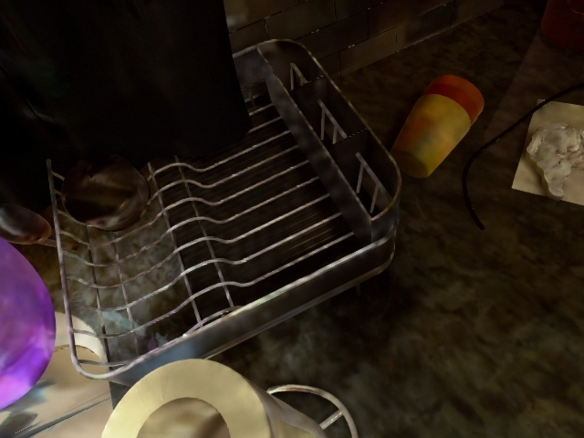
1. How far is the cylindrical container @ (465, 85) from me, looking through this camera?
Approximately 49.8 cm.
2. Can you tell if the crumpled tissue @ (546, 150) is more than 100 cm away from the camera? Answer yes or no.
No.
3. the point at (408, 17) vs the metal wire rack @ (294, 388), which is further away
The point at (408, 17).
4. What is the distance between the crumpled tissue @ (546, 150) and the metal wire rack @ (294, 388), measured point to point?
Approximately 40.7 cm.
